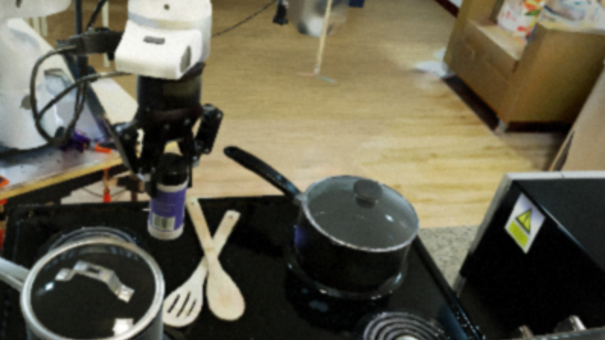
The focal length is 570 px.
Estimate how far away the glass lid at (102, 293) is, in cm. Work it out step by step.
Real span: about 17.7 cm
Endpoints: (21, 293), (164, 293)
Span in the image = 164 - 21 = 143 px
Distance from the camera = focal length * real span / span in the image = 570 * 17.7 / 143 = 70.6 cm
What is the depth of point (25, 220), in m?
1.006
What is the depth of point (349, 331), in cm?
91.9
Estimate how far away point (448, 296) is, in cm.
101.0
